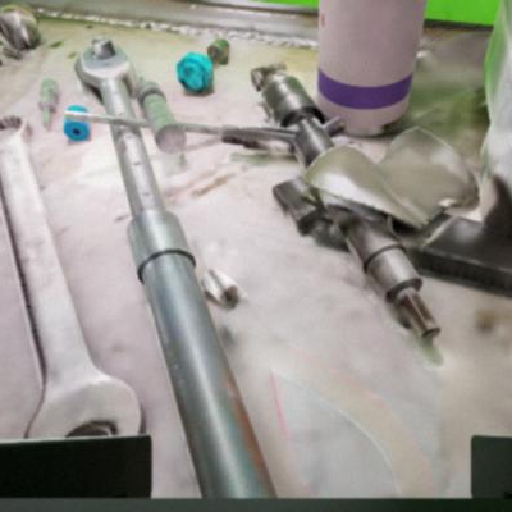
<question>Tell me the sideways offset of the silver wrench at [69, 353] relative to the end effector.
1. 4 inches left
2. 4 inches right</question>
<answer>1</answer>
<question>does the gripper need to shift right to line up with the dark grey injector assembly at [277, 87]
1. No
2. Yes</question>
<answer>1</answer>
<question>Please estimate how far the dark grey injector assembly at [277, 87] lies ahead of the gripper tips along its pointing axis.
1. 7 inches
2. 15 inches</question>
<answer>1</answer>
<question>Q: fingertip offset to the grey curved sheet in gripper frame?
1. 3 inches left, then 3 inches up, then 5 inches forward
2. 3 inches left, then 3 inches down, then 5 inches forward
3. 3 inches right, then 3 inches up, then 5 inches forward
4. 3 inches right, then 3 inches down, then 5 inches forward</question>
<answer>3</answer>
<question>I want to know the distance between the gripper fingertips and the grey ratchet wrench at [210, 397].
1. 3 inches
2. 6 inches</question>
<answer>1</answer>
<question>What's the planar correction from the current tool axis to pixel [437, 237]?
1. 3 inches left, then 2 inches up
2. 3 inches right, then 2 inches down
3. 3 inches left, then 2 inches down
4. 3 inches right, then 2 inches up</question>
<answer>4</answer>
<question>Along the direction of approach, how far does the silver wrench at [69, 353] lie ahead of the tips?
1. 2 inches
2. 4 inches
3. 6 inches</question>
<answer>2</answer>
